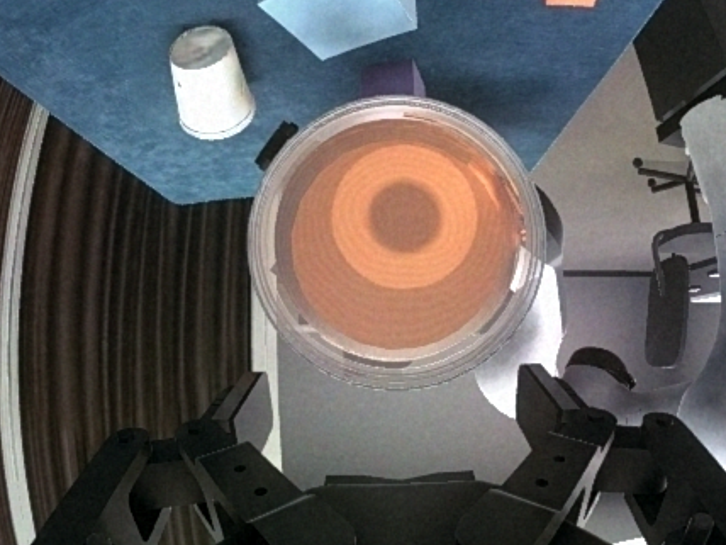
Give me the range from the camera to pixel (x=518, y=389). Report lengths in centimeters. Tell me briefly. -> From where the picture was taken, pixel (x=518, y=389) is about 14.0 centimeters away.
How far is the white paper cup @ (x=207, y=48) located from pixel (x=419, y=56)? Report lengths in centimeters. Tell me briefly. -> The distance separating the white paper cup @ (x=207, y=48) and pixel (x=419, y=56) is roughly 18.6 centimeters.
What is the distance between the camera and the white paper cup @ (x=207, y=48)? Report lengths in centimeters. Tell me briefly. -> In camera coordinates, the white paper cup @ (x=207, y=48) has a depth of 31.1 centimeters.
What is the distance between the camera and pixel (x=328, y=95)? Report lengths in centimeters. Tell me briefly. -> The camera is separated from pixel (x=328, y=95) by 44.1 centimeters.
